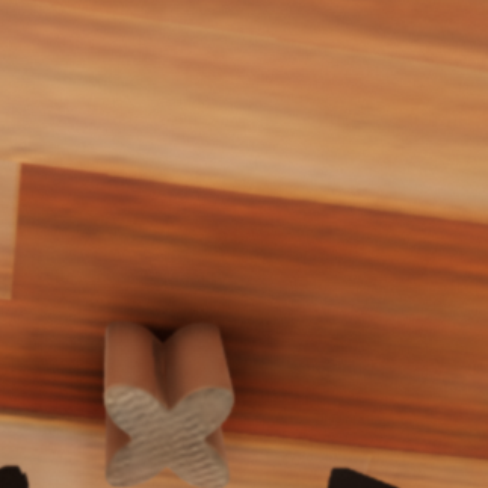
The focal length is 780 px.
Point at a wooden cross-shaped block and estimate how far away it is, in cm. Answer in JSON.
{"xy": [177, 413], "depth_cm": 15.0}
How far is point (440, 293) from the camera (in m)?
0.168
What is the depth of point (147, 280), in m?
0.165
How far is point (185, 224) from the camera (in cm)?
15.9
